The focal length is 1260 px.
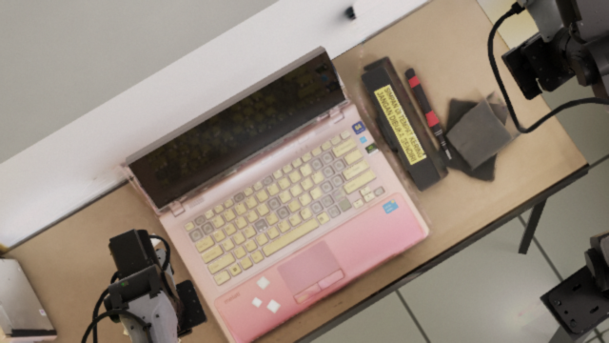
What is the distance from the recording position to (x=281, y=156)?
1926 mm

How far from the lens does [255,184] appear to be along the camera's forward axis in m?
1.919

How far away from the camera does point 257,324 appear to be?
1.873 meters

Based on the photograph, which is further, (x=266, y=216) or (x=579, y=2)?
(x=266, y=216)

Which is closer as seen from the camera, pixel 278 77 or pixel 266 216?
pixel 278 77

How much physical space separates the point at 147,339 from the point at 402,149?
0.582 m

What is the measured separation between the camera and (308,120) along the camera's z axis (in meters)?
1.911

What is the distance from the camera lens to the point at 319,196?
190.7cm

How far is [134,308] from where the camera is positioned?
156.0 cm

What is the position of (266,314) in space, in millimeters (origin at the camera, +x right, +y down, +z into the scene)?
(-56, 213, 1875)

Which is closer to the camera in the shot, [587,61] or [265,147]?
[587,61]

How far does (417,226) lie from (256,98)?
33.0cm

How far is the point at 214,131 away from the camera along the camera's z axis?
176.8 centimetres

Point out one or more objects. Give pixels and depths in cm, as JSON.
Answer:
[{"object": "long black box", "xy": [395, 125], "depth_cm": 192.8}, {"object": "dark gray cloth", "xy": [491, 164], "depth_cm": 191.5}, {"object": "pink laptop", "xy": [245, 217], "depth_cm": 190.9}]

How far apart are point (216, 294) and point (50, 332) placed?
25.5 cm

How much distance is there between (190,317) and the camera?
1.762 meters

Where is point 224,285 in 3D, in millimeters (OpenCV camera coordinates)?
(-120, 170, 1889)

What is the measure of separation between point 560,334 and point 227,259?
0.784 metres
